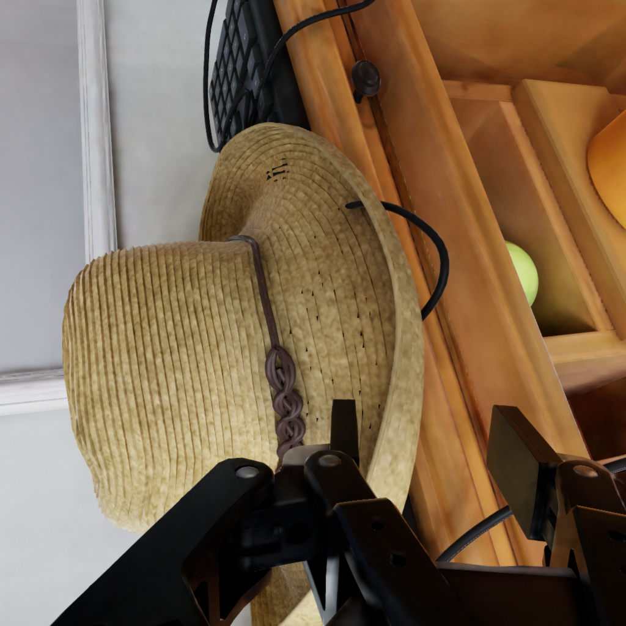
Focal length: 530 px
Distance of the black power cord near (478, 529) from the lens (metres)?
0.192 metres
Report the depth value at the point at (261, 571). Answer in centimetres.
11.7 centimetres
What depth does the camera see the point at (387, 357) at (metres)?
0.228 metres
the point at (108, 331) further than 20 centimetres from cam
yes
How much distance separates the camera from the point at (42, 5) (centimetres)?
60.1 centimetres
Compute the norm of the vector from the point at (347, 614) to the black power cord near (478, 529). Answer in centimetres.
12.7 centimetres
